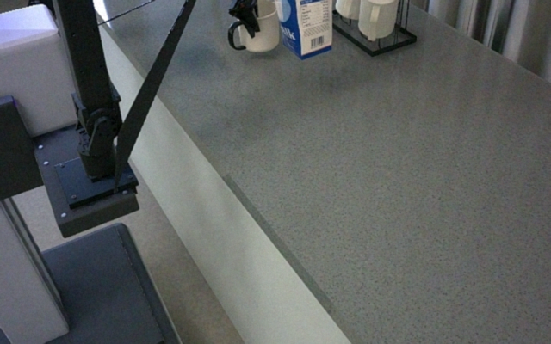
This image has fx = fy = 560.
Could you estimate how far the spot at pixel (516, 125) is from the camera?
a: 61.3 cm b: 104.3 cm c: 36.1 cm d: 21.2 cm
Answer: b
Would you say the black metal cup rack at pixel (361, 46) is behind the spot at pixel (154, 255), depth-wise, from the camera's view?
a: No b: Yes
Answer: a
Let me know the depth of the white cup at pixel (264, 39).
a: 56.4 cm b: 11.8 cm c: 25.8 cm d: 123.2 cm
Answer: d
In the actual world, the white cup at pixel (264, 39) is how far from the black metal cup rack at pixel (361, 46)?
a: 68.6 cm b: 39.4 cm c: 22.7 cm d: 13.0 cm
Answer: c
Does the spot at pixel (313, 171) or the spot at pixel (301, 258) sit farther from the camera?
a: the spot at pixel (313, 171) b: the spot at pixel (301, 258)
Answer: a
